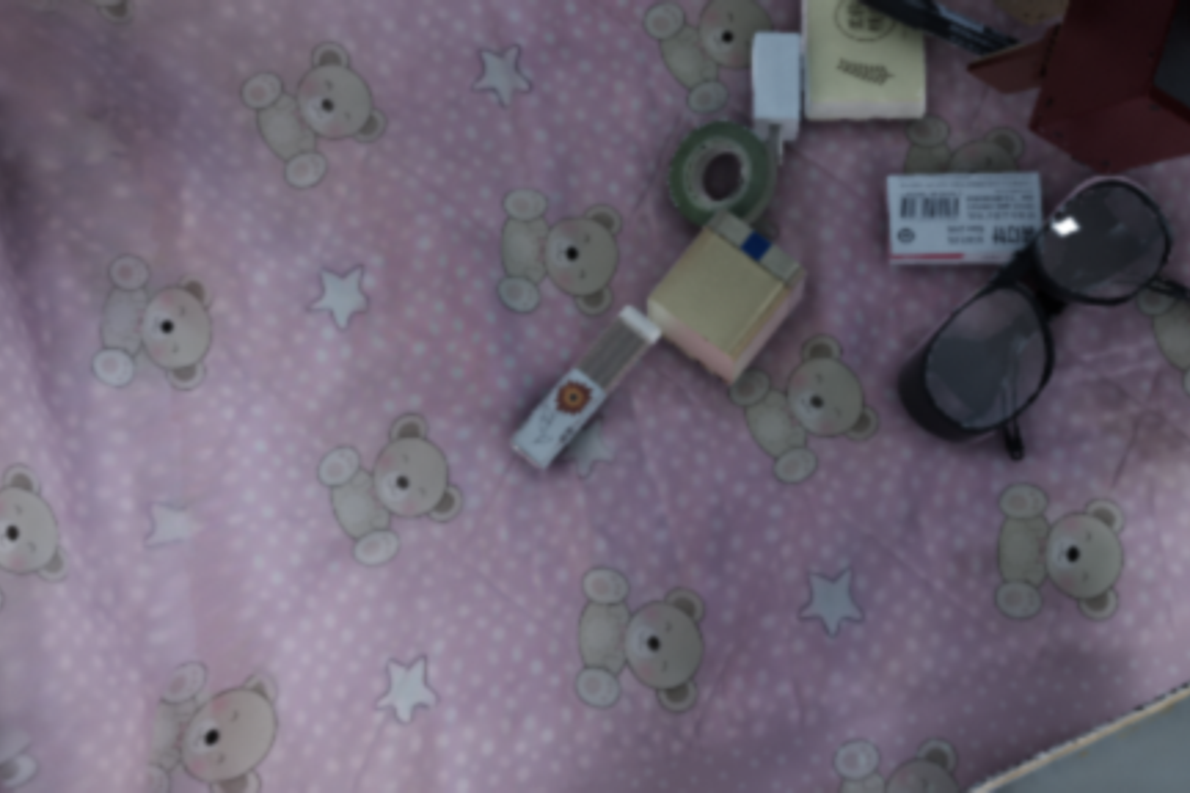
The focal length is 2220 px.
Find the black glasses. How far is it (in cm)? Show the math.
Position in the image: (1136, 235)
Endpoints: (938, 437), (1164, 215)
Size in the image = sqrt((1164 - 938)**2 + (437 - 215)**2) = 317 px
Physical size ~ 14.5 cm
Depth = focal length * physical size / size in the image = 2220 * 14.5 / 317 = 101.5 cm
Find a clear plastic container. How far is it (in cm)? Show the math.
Position in the image: (618, 351)
Endpoints: (524, 456), (636, 327)
Size in the image = sqrt((636 - 524)**2 + (456 - 327)**2) = 171 px
Physical size ~ 7.6 cm
Depth = focal length * physical size / size in the image = 2220 * 7.6 / 171 = 98.7 cm
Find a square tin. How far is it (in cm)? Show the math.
Position in the image: (701, 298)
Endpoints: (671, 270), (765, 341)
Size in the image = sqrt((765 - 671)**2 + (341 - 270)**2) = 118 px
Physical size ~ 5.3 cm
Depth = focal length * physical size / size in the image = 2220 * 5.3 / 118 = 99.7 cm
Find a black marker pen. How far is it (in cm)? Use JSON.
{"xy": [948, 28], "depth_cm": 99.2}
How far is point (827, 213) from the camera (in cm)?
100.4
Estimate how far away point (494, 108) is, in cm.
102.2
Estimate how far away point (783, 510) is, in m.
0.973
